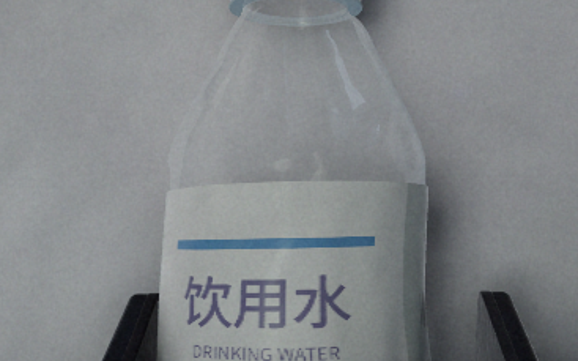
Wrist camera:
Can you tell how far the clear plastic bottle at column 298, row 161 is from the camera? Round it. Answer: about 6 in
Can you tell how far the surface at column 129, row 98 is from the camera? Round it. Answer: about 8 in
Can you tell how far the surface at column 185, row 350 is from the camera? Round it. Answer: about 6 in
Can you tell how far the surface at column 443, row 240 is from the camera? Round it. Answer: about 8 in
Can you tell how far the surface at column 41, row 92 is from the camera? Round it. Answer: about 8 in
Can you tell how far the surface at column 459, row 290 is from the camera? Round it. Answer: about 8 in
